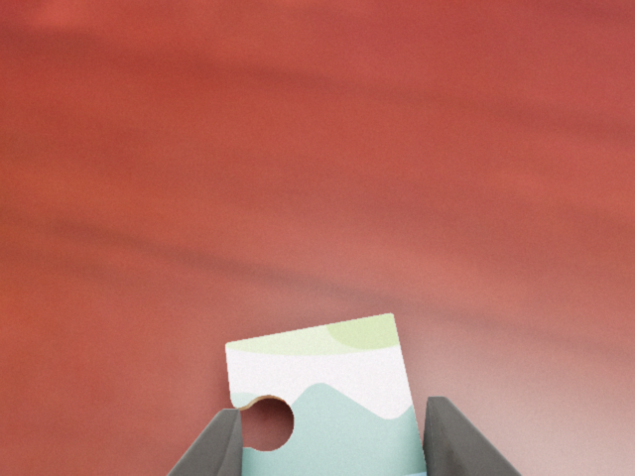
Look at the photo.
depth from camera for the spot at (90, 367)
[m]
Roughly 0.149 metres
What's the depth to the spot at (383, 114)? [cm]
Roughly 17.2 centimetres
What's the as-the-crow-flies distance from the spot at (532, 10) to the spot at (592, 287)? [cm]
Roughly 7.8 centimetres
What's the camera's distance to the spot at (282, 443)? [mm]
Roughly 139 millimetres
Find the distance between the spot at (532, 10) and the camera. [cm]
Roughly 18.2 centimetres
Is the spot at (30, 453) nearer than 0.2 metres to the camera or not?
Yes
